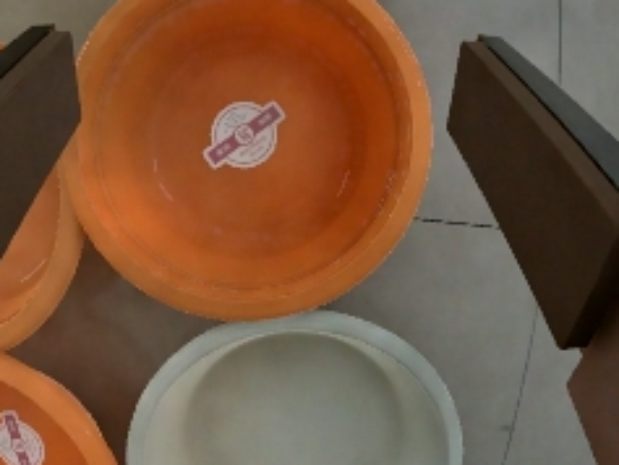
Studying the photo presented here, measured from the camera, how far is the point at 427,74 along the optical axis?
551 millimetres

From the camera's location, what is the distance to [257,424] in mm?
566

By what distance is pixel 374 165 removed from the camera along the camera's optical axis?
0.503m

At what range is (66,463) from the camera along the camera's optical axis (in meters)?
0.561

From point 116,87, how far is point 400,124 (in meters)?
0.248

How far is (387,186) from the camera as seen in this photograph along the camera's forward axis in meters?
0.470

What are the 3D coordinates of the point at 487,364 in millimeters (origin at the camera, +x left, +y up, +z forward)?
(-189, -141, 577)

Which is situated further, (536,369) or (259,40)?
(536,369)

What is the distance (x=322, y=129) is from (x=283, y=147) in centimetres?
4.2

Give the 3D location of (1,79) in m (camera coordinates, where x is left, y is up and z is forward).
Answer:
(0.036, 0.018, 0.058)

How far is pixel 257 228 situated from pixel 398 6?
0.267m

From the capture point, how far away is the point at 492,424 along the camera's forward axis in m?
0.582

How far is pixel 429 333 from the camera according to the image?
22.47 inches

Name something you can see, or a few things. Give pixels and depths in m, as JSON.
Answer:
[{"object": "orange basin", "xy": [270, 178], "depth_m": 0.547}]

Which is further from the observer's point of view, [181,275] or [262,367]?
[262,367]

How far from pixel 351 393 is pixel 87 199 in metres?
0.323

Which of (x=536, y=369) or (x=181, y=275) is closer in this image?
(x=181, y=275)

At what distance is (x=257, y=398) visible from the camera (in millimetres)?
564
